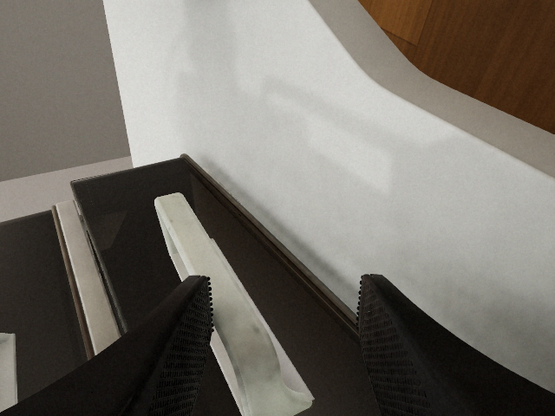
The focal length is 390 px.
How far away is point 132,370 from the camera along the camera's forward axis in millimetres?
63

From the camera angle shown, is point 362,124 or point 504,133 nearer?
point 504,133

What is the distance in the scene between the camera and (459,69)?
2.920 ft

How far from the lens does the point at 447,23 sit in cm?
88.3

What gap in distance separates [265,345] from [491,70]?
3.009ft

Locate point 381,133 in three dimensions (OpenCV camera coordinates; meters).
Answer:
(0.035, -0.025, 0.130)

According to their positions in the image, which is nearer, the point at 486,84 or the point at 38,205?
the point at 486,84

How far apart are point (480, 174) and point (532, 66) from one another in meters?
0.834

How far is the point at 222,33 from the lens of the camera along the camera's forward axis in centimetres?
21.2

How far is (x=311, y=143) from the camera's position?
0.167m

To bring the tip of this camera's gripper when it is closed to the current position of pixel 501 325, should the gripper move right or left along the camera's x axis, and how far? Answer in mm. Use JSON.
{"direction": "right", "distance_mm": 62}

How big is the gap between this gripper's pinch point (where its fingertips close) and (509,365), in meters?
0.068

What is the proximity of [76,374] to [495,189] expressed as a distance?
0.102 meters

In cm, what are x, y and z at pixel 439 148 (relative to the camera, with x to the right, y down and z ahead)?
(4.7, -1.7, 11.3)

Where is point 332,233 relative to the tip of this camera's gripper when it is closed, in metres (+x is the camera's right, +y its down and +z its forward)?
(0.023, -0.014, 0.063)

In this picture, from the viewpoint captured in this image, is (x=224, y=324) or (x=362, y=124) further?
(x=362, y=124)

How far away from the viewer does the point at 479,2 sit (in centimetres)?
81.0

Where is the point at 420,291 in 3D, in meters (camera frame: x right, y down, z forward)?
(0.049, 0.029, 0.135)

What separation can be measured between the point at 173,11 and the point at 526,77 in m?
0.768

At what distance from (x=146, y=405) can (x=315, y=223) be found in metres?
0.129

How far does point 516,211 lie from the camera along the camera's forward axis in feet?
0.322

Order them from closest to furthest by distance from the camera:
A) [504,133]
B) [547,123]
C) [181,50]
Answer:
[504,133]
[181,50]
[547,123]

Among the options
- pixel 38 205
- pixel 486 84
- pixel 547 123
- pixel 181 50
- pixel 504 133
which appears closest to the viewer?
pixel 504 133

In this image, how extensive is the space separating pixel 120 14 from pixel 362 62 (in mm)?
357

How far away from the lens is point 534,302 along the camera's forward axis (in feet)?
0.330

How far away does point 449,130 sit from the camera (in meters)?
0.108

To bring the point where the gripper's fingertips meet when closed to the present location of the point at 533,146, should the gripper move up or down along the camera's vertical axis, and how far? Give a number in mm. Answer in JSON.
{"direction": "up", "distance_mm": 41}
